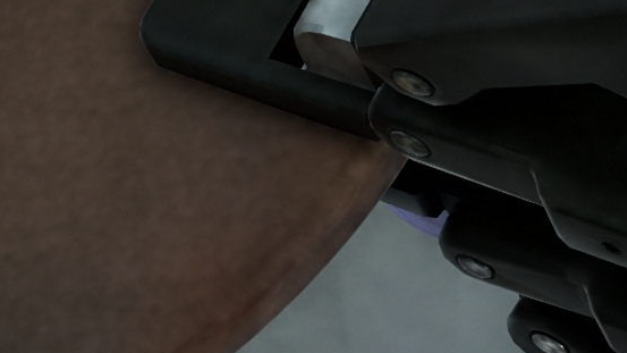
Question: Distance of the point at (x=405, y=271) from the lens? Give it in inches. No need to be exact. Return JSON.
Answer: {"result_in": 24}

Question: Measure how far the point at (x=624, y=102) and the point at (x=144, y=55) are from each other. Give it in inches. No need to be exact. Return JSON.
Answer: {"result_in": 3}

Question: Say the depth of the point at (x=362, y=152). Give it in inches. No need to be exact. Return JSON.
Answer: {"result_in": 21}

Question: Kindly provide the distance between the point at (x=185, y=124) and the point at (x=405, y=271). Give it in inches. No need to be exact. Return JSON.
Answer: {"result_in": 4}

